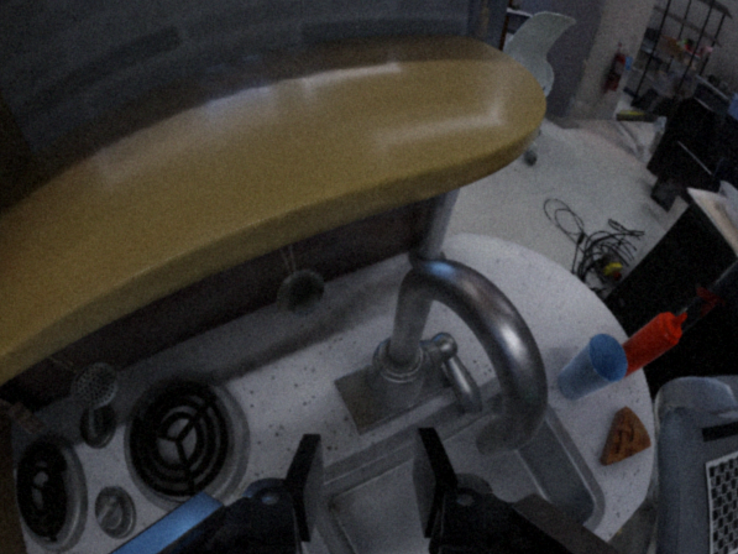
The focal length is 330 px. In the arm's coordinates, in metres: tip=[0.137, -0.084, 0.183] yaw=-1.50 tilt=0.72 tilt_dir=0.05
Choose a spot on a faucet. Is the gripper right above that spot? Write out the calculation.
Faucet: at (433, 281)
Going straight down, the gripper lands at: (364, 482)
Gap right in the picture ~ 0.024 m
Gap up in the picture ~ 0.062 m
Picture right, in the arm's axes = (cos(yaw), sin(yaw)) = (cos(-1.50), sin(-1.50)) = (0.071, -0.997)
Picture up, in the arm's axes = (-sin(yaw), cos(yaw)) = (0.997, 0.071)
Move = gap right * picture right + gap up * picture up = 0.024 * (0.071, -0.997) + 0.062 * (0.997, 0.071) = (0.064, -0.020) m
New position = tip + move = (0.137, -0.084) + (0.064, -0.020) = (0.201, -0.104) m
Length of the move = sqrt(0.064**2 + (-0.020)**2) = 0.067 m
Lined up (within 0.02 m)? 0.067 >= 0.02, so no
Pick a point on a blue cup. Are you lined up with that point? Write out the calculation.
Blue cup: at (587, 372)
Going straight down, the gripper lands at: (364, 482)
Gap right in the picture ~ 0.191 m
Gap up in the picture ~ 0.068 m
Picture right, in the arm's axes = (cos(yaw), sin(yaw)) = (cos(-1.50), sin(-1.50)) = (0.071, -0.997)
Picture up, in the arm's axes = (-sin(yaw), cos(yaw)) = (0.997, 0.071)
Move = gap right * picture right + gap up * picture up = 0.191 * (0.071, -0.997) + 0.068 * (0.997, 0.071) = (0.081, -0.186) m
New position = tip + move = (0.137, -0.084) + (0.081, -0.186) = (0.218, -0.270) m
Length of the move = sqrt(0.081**2 + (-0.186)**2) = 0.203 m
Lined up (within 0.02 m)? 0.203 >= 0.02, so no
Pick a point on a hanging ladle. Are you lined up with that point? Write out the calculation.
Hanging ladle: at (296, 303)
Going straight down, the gripper lands at: (364, 482)
Gap right in the picture ~ -0.054 m
Gap up in the picture ~ 0.122 m
Picture right, in the arm's axes = (cos(yaw), sin(yaw)) = (cos(-1.50), sin(-1.50)) = (0.071, -0.997)
Picture up, in the arm's axes = (-sin(yaw), cos(yaw)) = (0.997, 0.071)
Move = gap right * picture right + gap up * picture up = -0.054 * (0.071, -0.997) + 0.122 * (0.997, 0.071) = (0.118, 0.062) m
New position = tip + move = (0.137, -0.084) + (0.118, 0.062) = (0.255, -0.022) m
Length of the move = sqrt(0.118**2 + 0.062**2) = 0.133 m
Lined up (within 0.02 m)? 0.133 >= 0.02, so no
